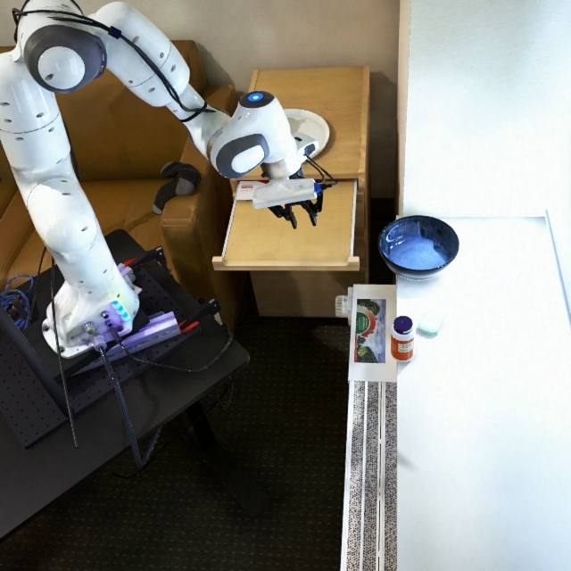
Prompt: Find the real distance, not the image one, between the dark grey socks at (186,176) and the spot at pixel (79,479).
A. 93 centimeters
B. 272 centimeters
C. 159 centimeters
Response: A

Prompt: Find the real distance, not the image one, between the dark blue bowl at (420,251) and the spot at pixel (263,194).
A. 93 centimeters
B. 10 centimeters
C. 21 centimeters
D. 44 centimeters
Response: D

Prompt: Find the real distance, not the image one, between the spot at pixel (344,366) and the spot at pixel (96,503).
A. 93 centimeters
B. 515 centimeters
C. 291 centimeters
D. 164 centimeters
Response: A

